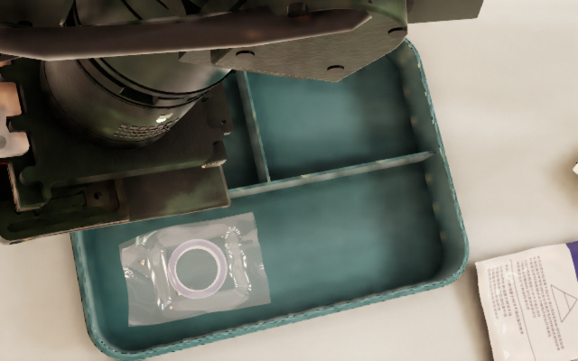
How far from the surface at (265, 11) is the clear plastic bag seen at (210, 262)? A rough figure will do. -> Roughly 0.26 meters.
Say the depth of the clear plastic bag seen at (210, 262). A rough figure will do. -> Its depth is about 0.37 meters.
Depth reading at the surface at (265, 11)? A rough figure will do. -> It's roughly 0.12 meters from the lens.
Does the gap between the lens and the surface at (74, 285) exceed 0.3 meters? -> yes
what's the real distance the surface at (299, 293) to the surface at (74, 285)
A rough figure will do. -> Estimated: 0.13 meters.
